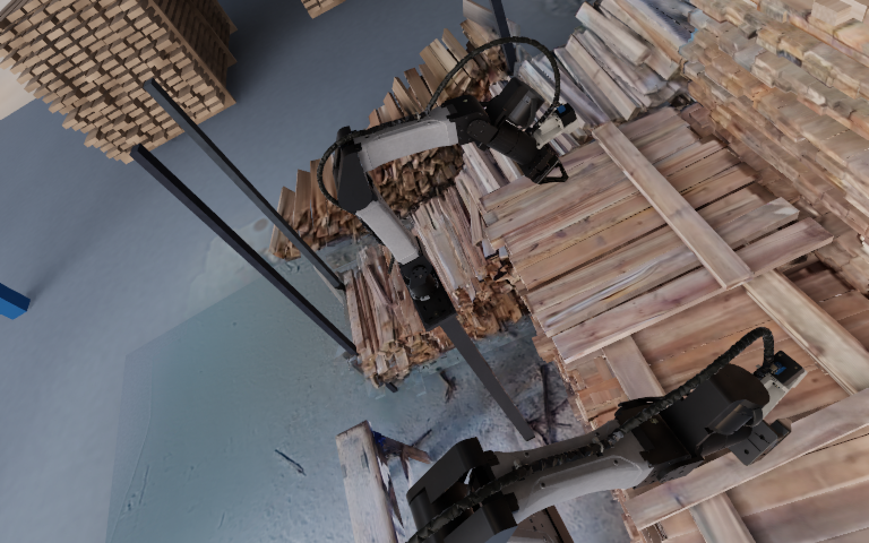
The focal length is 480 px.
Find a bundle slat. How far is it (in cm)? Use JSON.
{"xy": [642, 221], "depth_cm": 102.1}
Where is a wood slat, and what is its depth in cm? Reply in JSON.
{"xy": [641, 378], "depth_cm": 86.7}
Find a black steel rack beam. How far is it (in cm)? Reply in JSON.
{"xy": [285, 286], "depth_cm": 170.4}
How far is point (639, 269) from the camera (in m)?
0.96
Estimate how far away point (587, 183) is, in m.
1.13
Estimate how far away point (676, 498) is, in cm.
73.1
